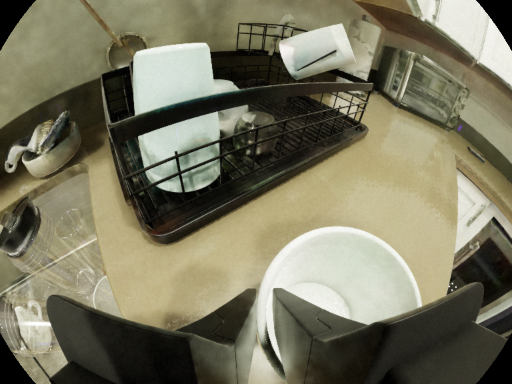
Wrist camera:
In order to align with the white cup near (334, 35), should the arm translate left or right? I'm going with right.
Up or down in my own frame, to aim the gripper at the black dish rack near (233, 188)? Move up.
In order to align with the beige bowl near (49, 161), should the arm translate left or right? I'm going with left.
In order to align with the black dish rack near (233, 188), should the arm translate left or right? I'm going with left.
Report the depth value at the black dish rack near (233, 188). Around 225 mm.
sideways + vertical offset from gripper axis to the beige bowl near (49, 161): Move 327 mm to the left and 102 mm up.
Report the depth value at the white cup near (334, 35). Around 229 mm.
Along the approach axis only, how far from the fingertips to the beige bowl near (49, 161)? Around 105 mm to go.
